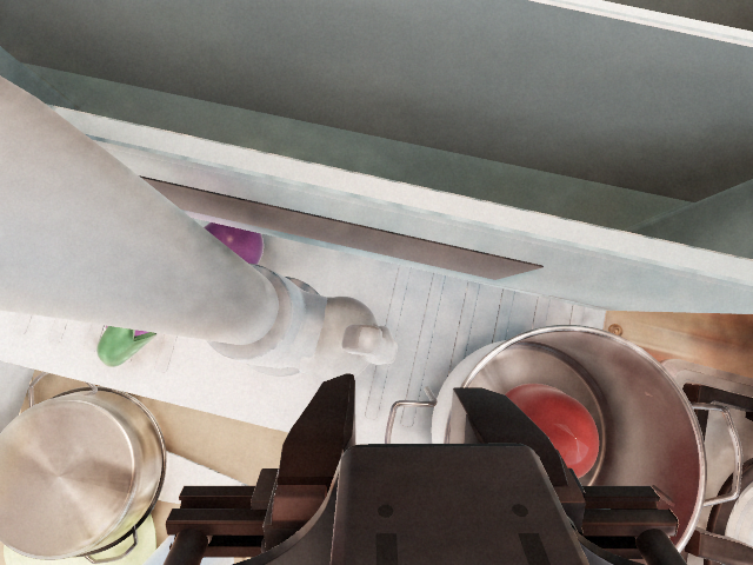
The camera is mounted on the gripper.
gripper-frame in-plane gripper move to the silver metal pan near 98,454 (cm; count right and down as positive):
-16.9, 10.6
Cam-frame gripper up/down to face the tap lever:
up
finger-to-point 264,219 gap (cm):
7.1
fingertip-to-tap lever lateral offset (cm; count right as positive):
-1.3
lateral and vertical fingertip move to point 237,97 (cm; positive means right and down):
-5.3, -8.5
the tap lever camera distance (cm):
14.1
point 731,378 offset from gripper (L/R) (cm; count right as positive):
16.0
